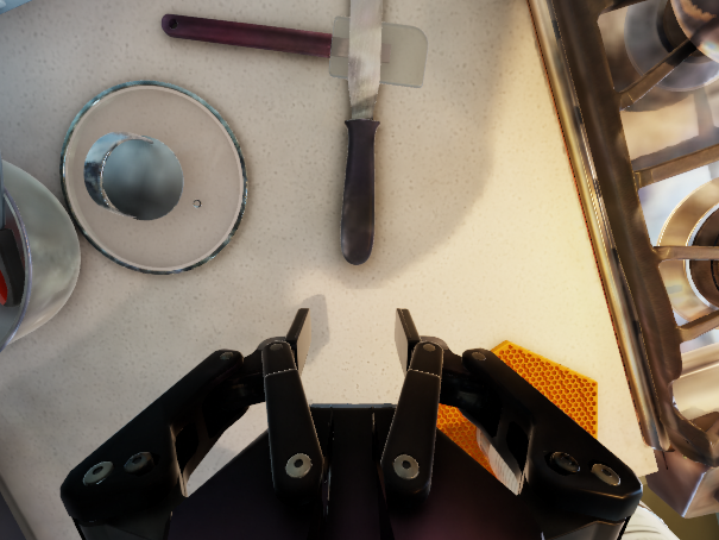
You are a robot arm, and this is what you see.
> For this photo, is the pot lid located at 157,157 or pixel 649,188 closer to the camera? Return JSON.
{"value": "pot lid located at 157,157"}
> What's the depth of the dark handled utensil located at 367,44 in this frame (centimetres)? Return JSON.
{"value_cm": 23.9}
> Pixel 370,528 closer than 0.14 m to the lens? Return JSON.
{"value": true}
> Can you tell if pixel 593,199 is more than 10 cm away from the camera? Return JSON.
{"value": true}
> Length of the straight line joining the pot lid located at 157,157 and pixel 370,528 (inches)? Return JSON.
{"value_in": 11.4}
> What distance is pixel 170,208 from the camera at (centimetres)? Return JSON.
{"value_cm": 23.9}
